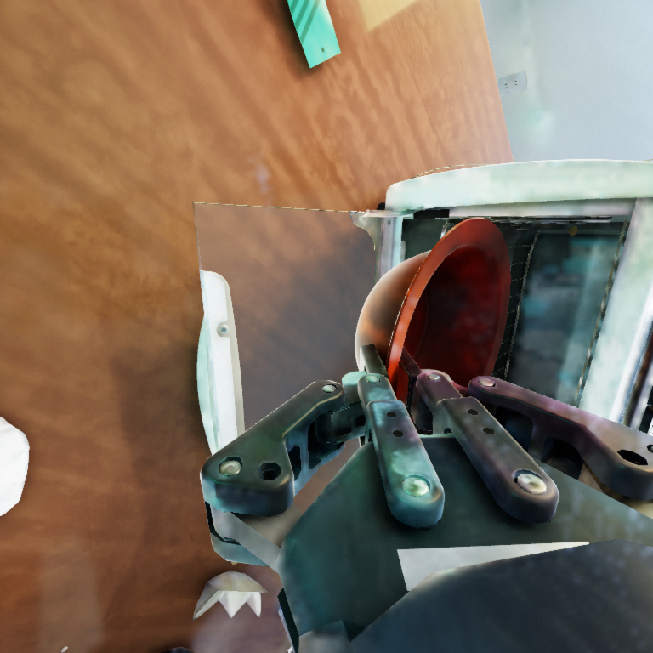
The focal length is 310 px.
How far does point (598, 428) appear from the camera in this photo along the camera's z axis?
0.09 meters

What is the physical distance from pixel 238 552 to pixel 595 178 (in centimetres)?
23.3

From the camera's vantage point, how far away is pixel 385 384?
0.388 feet

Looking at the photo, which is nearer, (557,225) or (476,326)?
(476,326)

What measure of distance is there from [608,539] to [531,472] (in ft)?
0.05

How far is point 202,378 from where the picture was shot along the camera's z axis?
0.720ft

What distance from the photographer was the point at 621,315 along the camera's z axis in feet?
0.58

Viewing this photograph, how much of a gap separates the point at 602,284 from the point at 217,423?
1.412 feet

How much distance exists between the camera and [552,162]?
0.18m

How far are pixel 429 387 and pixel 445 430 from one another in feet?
0.07

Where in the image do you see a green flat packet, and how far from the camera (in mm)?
(306, 11), 212 mm

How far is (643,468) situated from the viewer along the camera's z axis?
77mm

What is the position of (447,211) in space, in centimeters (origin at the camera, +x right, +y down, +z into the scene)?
(9.2, -8.8, 23.8)

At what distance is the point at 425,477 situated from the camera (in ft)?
0.23

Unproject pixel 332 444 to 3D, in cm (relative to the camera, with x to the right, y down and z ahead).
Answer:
(0.2, 4.5, 12.0)

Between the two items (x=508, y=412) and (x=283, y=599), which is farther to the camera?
(x=508, y=412)

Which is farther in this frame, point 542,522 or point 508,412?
point 508,412

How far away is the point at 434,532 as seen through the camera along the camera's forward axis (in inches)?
2.54
